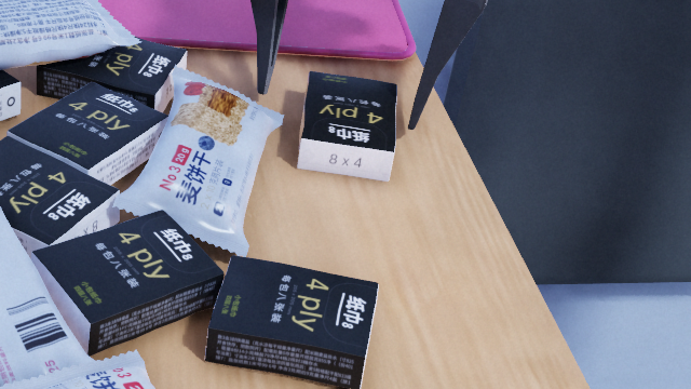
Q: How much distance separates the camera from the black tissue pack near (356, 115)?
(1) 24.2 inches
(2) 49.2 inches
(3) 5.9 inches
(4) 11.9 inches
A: (1)
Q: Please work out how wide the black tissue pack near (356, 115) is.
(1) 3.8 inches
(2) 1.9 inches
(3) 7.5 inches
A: (2)
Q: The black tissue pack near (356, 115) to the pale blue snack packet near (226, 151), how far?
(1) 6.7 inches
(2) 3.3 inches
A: (2)
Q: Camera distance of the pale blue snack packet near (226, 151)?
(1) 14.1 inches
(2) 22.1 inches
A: (2)
